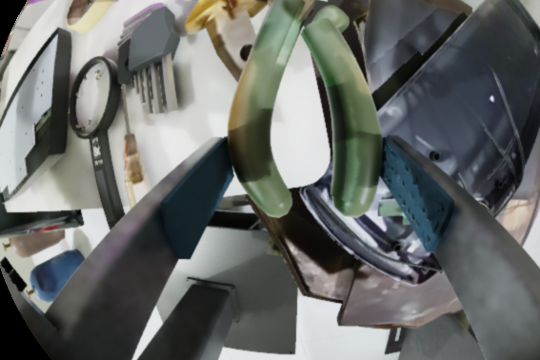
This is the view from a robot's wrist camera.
(1) The black case at column 55, row 130: offset from the fingertips, in the hand frame?
Solution: Left by 10.9 in, up by 0.6 in and forward by 1.7 in.
(2) Looking down the gripper's axis, how far ahead of the tips is the amber handled small screwdriver at column 141, row 184?
Solution: 1.2 in.
(3) Which one's nearer to the gripper jaws — the black magnifying glass at column 91, row 103 or the yellow tape roll at column 97, row 19?
Solution: The black magnifying glass.
(4) Along the tool's up/down axis, how far is the amber handled small screwdriver at column 141, row 184 from the gripper's pointing line?
Solution: Down by 1.4 in.
